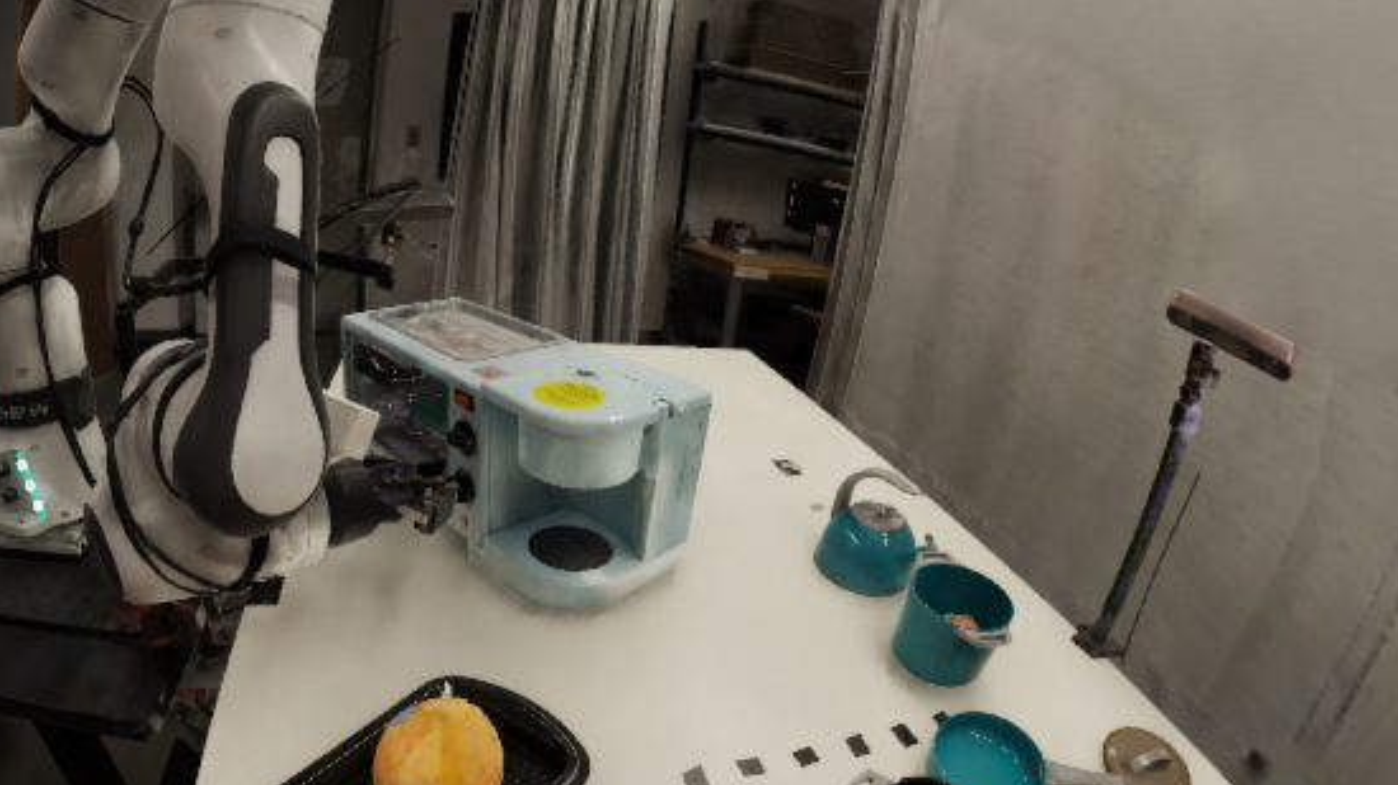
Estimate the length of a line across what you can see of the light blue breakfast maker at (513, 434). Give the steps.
Actual size ≈ 23.6 cm
Opposite edges: (490, 576), (528, 350)
Size in the image = sqrt((528 - 490)^2 + (576 - 350)^2) = 229 px
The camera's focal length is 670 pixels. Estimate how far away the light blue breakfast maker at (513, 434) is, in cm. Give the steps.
Distance from the camera = focal length * actual size / size in the image = 670 * 23.6 / 229 = 69.0 cm
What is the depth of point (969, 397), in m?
1.22
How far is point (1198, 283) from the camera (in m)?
0.71
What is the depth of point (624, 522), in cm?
69.1
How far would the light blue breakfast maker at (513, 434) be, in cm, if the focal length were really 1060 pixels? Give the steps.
Distance from the camera = focal length * actual size / size in the image = 1060 * 23.6 / 229 = 109.2 cm
